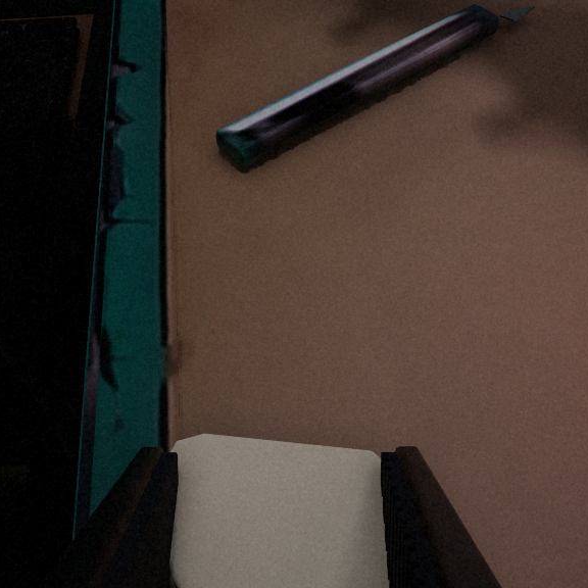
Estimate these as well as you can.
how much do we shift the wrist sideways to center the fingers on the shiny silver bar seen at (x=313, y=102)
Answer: Right 0.4 inches.
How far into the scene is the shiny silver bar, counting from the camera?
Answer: 10.8 inches.
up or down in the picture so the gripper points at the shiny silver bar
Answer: Up.
